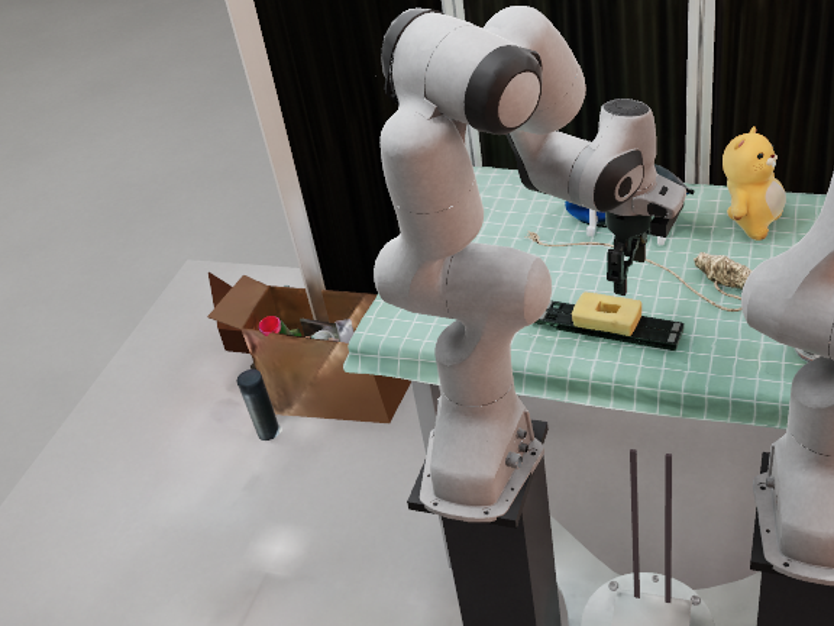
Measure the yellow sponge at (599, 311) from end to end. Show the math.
Physical size ~ 11.7 cm
Opposite edges: (573, 307), (639, 319)
Apparent size = sqrt((639 - 573)**2 + (319 - 307)**2) = 67 px
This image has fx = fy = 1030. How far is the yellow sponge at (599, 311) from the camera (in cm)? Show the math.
Distance from the camera = focal length * physical size / apparent size = 1030 * 11.7 / 67 = 179.9 cm
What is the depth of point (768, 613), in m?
1.570
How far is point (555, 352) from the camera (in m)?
1.801
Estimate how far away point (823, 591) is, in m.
1.499
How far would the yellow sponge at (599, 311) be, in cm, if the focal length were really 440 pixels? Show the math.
Distance from the camera = focal length * physical size / apparent size = 440 * 11.7 / 67 = 76.8 cm
